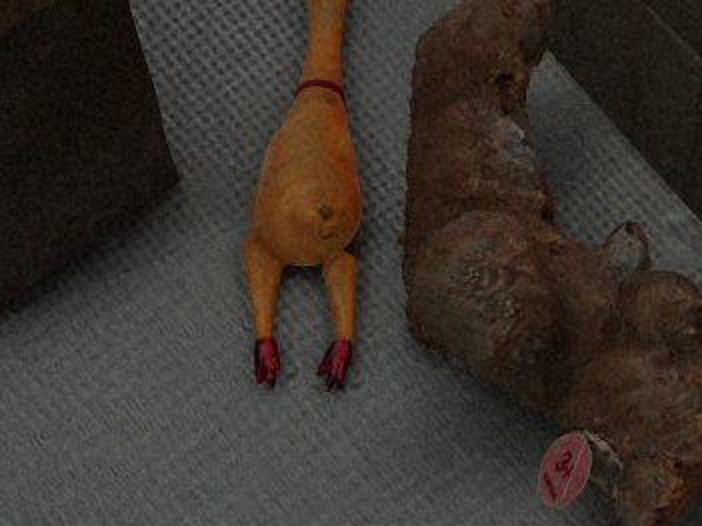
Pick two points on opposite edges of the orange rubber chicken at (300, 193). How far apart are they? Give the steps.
True size ~ 7.0 cm
Opposite edges: (254, 191), (361, 197)
Size in pixels = sqrt((361 - 254)**2 + (197 - 191)**2) = 107 px
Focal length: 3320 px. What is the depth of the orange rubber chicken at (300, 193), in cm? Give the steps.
Distance from the camera = focal length * true size / size in pixels = 3320 * 7.0 / 107 = 217.2 cm
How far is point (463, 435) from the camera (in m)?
2.099
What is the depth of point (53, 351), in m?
2.110
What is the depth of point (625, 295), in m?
2.008
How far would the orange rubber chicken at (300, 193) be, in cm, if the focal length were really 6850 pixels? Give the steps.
Distance from the camera = focal length * true size / size in pixels = 6850 * 7.0 / 107 = 448.1 cm
